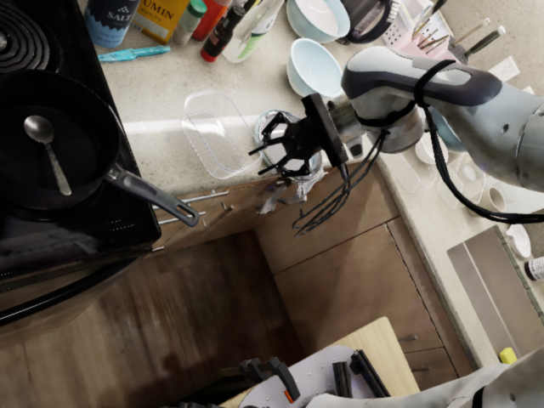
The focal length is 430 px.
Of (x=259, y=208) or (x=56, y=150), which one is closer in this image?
(x=56, y=150)

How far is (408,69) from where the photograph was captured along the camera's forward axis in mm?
600

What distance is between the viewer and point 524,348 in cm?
156.5

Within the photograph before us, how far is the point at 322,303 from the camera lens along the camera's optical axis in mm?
1646

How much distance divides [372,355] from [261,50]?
0.844m

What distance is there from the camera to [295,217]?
167.2 cm

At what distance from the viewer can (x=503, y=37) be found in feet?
5.097

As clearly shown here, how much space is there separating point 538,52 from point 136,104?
138.1 centimetres

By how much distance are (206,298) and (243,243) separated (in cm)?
32.4

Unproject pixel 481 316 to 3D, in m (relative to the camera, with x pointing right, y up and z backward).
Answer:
(0.755, -0.406, -1.546)

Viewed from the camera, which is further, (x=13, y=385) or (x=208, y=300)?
(x=208, y=300)

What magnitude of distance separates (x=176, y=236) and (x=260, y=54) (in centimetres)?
63.7

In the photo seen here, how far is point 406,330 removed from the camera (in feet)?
4.524

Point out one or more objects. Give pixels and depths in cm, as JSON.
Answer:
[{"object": "light blue bowl", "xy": [294, 19], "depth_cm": 122.7}, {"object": "dark handled utensil", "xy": [499, 33], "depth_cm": 128.2}, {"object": "clear plastic container", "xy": [218, 121], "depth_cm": 97.9}]

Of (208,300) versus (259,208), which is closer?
(259,208)

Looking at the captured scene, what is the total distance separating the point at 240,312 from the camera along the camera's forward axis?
180.8cm

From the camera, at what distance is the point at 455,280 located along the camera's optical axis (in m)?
1.270

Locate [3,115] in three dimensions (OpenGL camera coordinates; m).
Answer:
(-0.407, 0.135, -0.651)
